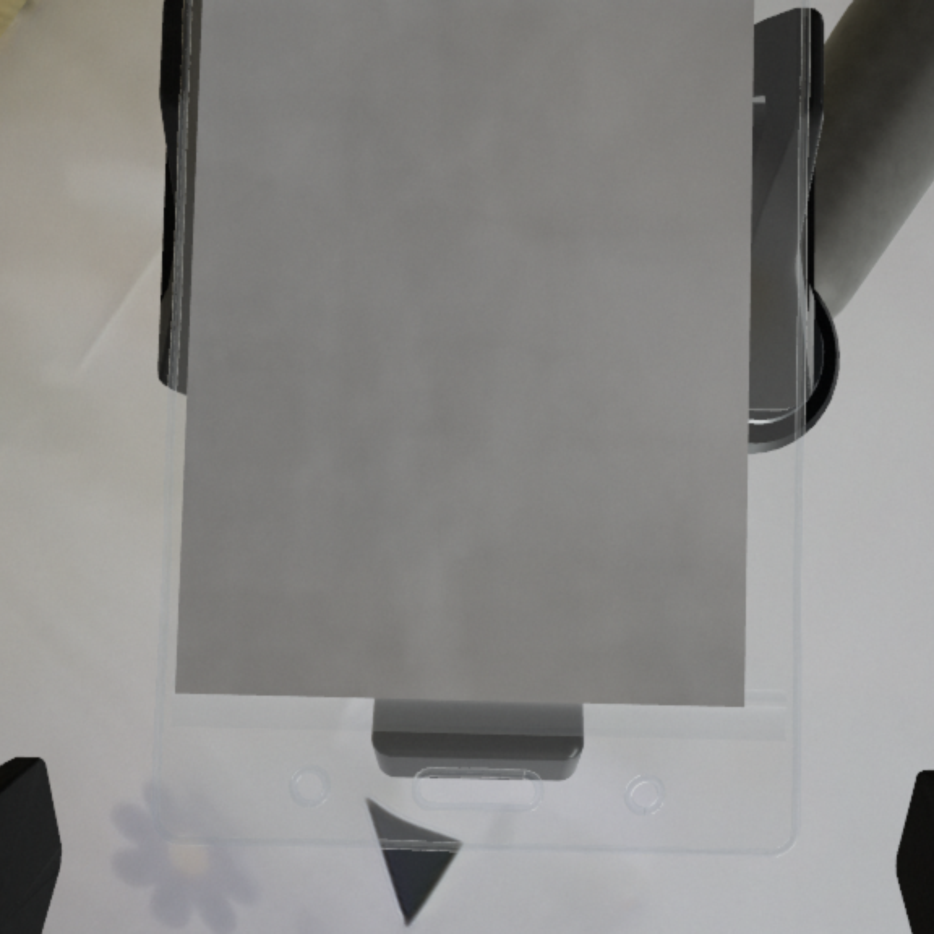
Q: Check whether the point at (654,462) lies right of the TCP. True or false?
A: true
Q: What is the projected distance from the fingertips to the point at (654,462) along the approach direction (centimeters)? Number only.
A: 2.7
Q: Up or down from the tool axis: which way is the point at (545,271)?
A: up
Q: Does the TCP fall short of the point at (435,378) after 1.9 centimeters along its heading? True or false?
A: true
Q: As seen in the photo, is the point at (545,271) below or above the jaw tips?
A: above
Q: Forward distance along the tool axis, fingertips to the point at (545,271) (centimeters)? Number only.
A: 3.8
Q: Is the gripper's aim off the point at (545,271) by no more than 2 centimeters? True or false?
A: false
